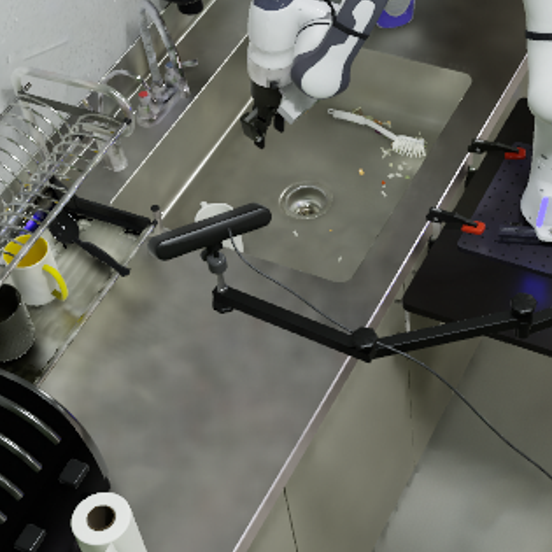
| the paper towel roll at pixel (x=109, y=547) depth (m) | 1.77 |
| the spot at (x=358, y=319) depth (m) | 2.23 |
| the spot at (x=549, y=30) depth (m) | 1.93 |
